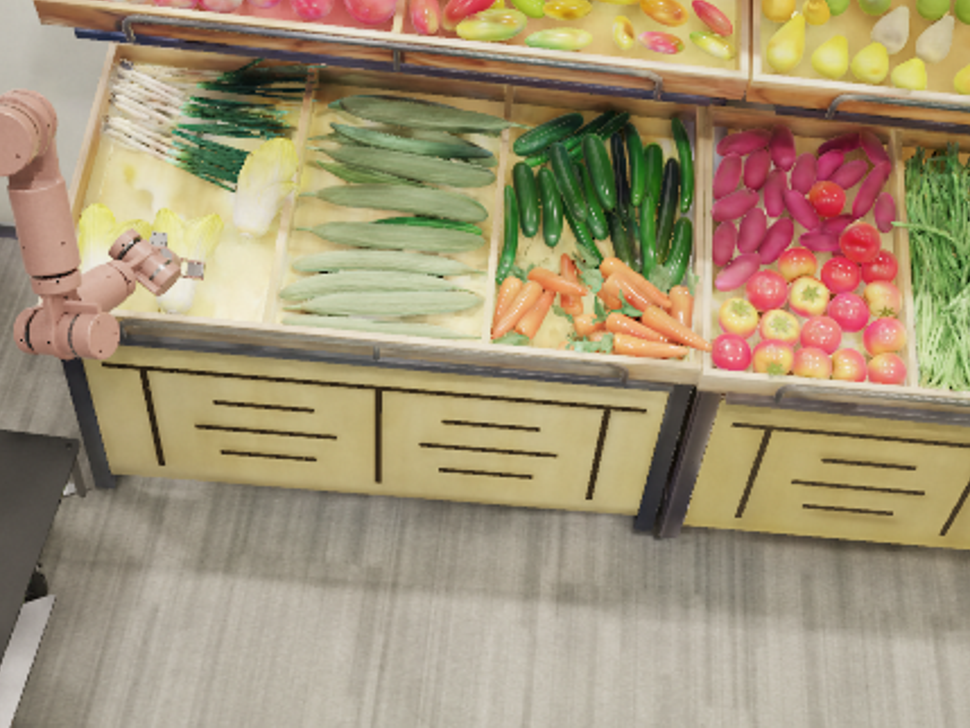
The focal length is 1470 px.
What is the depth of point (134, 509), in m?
3.087
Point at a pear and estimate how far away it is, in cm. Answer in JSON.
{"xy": [792, 48], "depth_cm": 250.6}
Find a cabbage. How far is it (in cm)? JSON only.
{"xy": [272, 186], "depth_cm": 272.8}
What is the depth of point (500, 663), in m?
2.965
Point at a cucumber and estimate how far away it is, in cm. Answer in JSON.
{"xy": [668, 188], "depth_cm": 290.1}
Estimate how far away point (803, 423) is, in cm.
283.7
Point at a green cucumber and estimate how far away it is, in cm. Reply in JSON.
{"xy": [371, 193], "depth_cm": 279.5}
